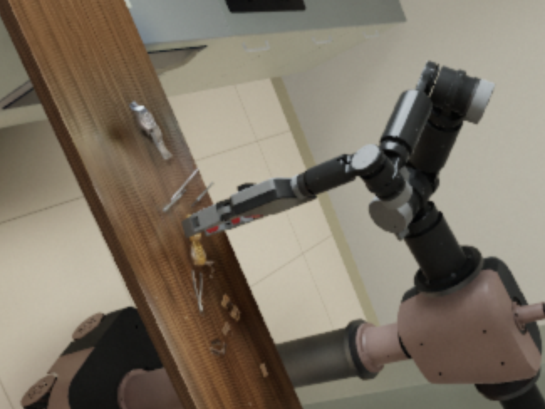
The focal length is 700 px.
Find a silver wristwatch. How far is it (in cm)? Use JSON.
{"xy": [143, 116], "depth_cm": 144.6}
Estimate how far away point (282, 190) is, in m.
1.29
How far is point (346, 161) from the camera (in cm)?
126.4
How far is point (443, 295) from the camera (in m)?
1.58
